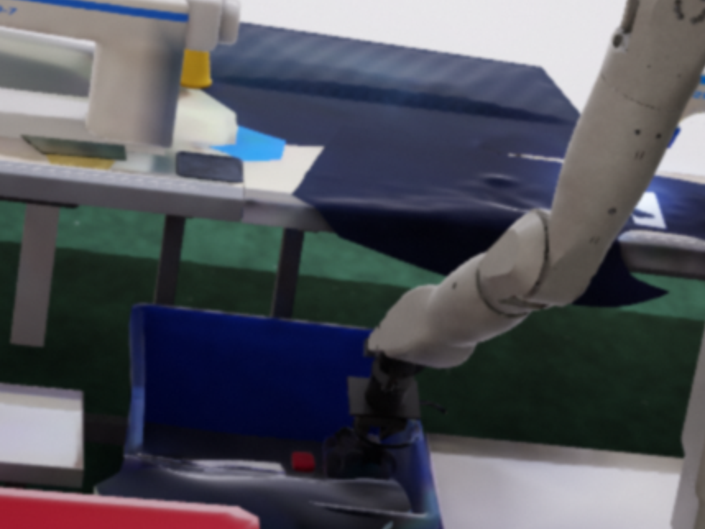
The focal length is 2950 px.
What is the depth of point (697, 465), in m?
3.728
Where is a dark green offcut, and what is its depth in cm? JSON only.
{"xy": [71, 147], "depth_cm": 437.2}
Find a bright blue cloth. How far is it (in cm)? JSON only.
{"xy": [258, 147], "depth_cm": 449.7}
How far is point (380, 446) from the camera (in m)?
4.237
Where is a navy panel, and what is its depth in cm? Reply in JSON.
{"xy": [357, 79], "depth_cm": 479.3}
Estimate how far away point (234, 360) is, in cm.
457.9
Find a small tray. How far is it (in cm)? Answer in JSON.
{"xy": [204, 170], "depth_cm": 437.9}
